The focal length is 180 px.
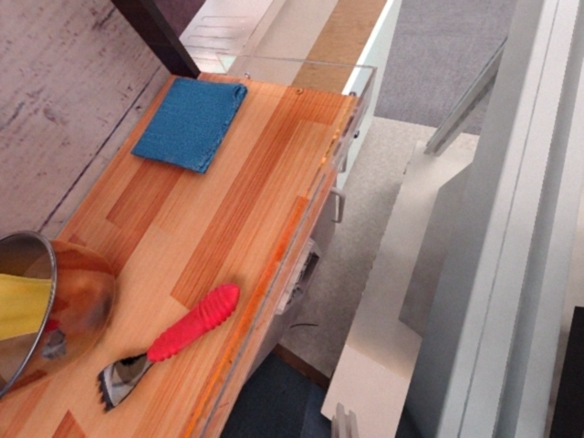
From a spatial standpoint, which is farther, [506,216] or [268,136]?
[268,136]

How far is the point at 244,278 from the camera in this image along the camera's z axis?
0.446ft

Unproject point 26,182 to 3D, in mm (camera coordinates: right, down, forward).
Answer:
(-249, -34, 166)

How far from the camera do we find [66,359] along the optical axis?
12.5 cm

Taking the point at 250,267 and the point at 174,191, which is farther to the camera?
the point at 174,191

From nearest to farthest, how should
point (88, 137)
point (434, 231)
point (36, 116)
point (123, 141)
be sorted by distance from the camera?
point (36, 116)
point (88, 137)
point (123, 141)
point (434, 231)

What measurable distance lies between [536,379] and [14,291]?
1.080 ft

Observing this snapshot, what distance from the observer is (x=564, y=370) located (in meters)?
0.09

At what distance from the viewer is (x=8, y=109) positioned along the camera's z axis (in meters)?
0.15

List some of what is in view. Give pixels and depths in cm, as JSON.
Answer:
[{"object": "blue napkin", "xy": [191, 136], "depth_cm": 18.4}, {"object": "fork", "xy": [124, 383], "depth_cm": 12.5}]

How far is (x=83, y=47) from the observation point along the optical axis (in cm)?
16.6

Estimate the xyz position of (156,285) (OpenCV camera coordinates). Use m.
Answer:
(-0.116, 0.056, 0.152)

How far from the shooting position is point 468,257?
4.74 inches

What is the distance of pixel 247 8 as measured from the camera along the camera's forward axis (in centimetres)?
23.6

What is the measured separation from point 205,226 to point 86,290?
0.09 meters

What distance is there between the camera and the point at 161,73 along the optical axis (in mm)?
223

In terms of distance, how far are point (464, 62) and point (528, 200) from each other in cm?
109.7

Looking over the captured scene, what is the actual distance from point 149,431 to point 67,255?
137mm
